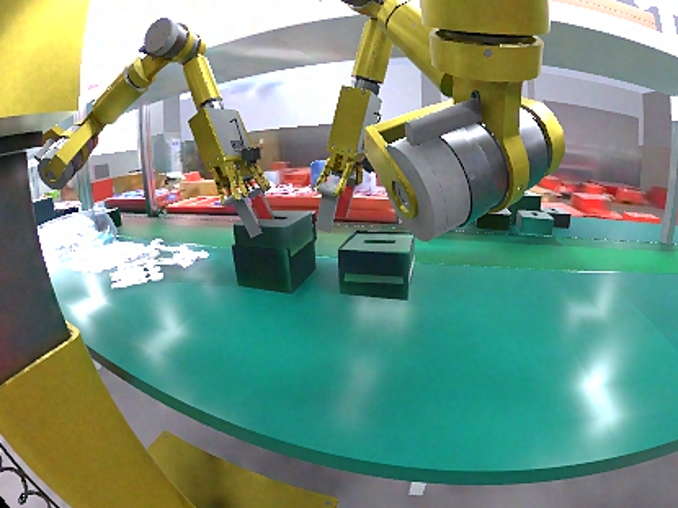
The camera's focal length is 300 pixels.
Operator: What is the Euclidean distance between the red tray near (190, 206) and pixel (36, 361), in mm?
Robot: 1098 millimeters
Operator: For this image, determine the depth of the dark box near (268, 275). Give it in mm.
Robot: 479 millimeters
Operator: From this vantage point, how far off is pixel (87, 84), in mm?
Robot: 723 millimeters
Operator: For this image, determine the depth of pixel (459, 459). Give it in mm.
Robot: 189 millimeters
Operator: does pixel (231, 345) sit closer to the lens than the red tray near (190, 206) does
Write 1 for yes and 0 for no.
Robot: 1
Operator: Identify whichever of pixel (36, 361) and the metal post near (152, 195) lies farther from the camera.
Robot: The metal post near (152, 195)
